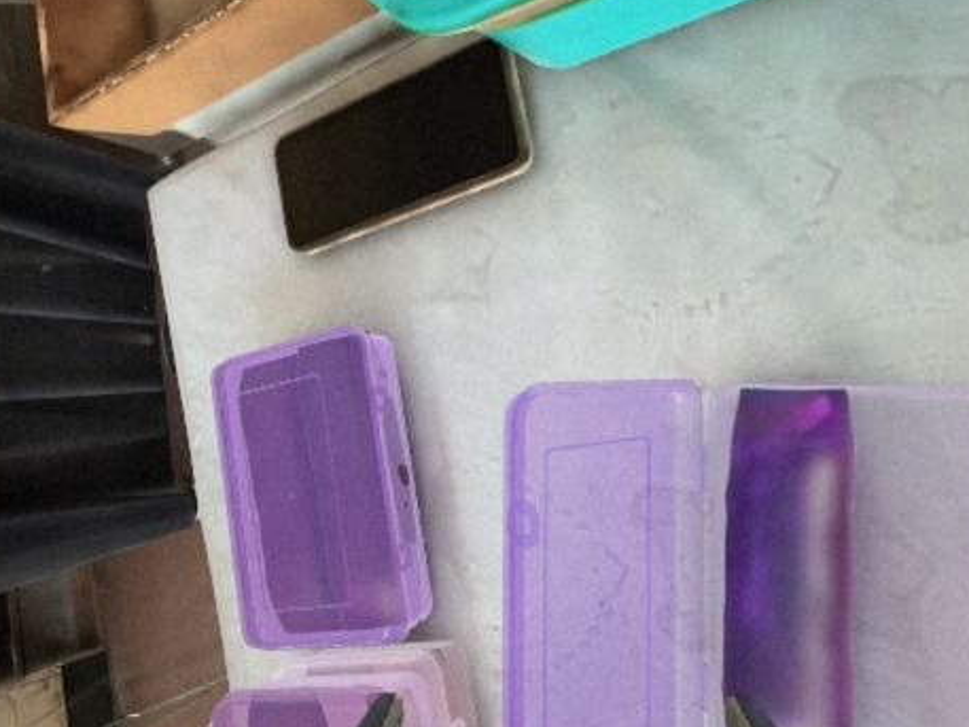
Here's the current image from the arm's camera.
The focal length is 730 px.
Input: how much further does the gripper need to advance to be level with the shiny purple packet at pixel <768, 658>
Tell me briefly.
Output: 77mm or so.
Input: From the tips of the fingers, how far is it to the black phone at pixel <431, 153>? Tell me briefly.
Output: About 269mm straight-line.
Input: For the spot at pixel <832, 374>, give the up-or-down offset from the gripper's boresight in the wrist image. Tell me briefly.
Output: Offset is 92mm up.
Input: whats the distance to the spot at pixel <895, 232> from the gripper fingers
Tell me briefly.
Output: The gap is 215mm.
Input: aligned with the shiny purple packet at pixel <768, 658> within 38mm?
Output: no
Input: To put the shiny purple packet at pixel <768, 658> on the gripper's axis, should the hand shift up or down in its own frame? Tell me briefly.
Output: Go down.
